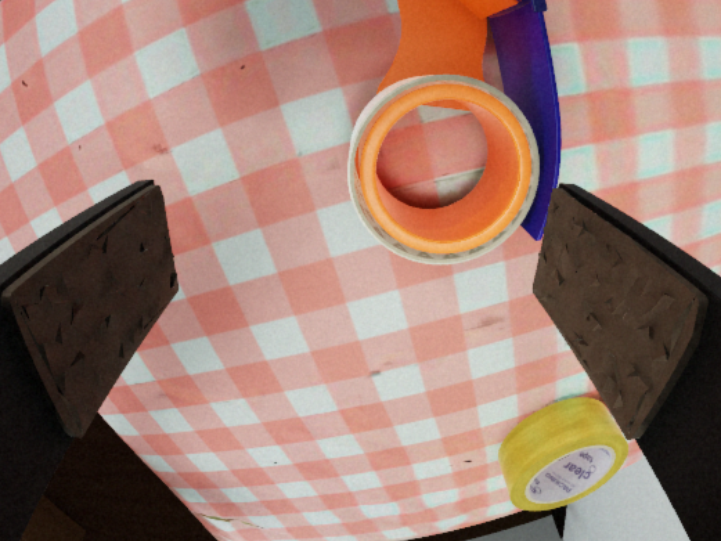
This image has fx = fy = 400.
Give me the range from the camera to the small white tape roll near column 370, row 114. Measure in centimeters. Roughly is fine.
Close to 14 centimeters.
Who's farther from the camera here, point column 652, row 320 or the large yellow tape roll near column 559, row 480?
Farther: the large yellow tape roll near column 559, row 480
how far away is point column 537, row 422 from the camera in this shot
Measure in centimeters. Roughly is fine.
The depth is 28 centimeters.
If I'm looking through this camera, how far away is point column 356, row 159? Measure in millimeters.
That's 196 millimeters.
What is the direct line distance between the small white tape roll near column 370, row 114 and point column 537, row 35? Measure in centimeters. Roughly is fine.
Around 7 centimeters.
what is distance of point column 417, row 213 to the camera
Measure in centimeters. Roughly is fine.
The camera is 20 centimeters from point column 417, row 213.
